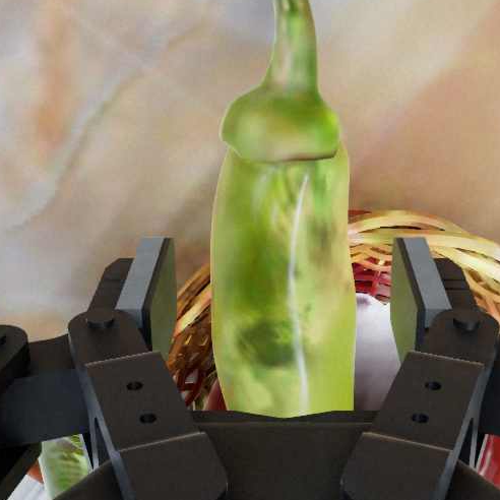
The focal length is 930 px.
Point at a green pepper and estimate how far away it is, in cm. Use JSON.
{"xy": [272, 354], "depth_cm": 23.2}
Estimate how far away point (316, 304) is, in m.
0.226
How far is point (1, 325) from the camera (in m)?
0.168
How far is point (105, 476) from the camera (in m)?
0.131
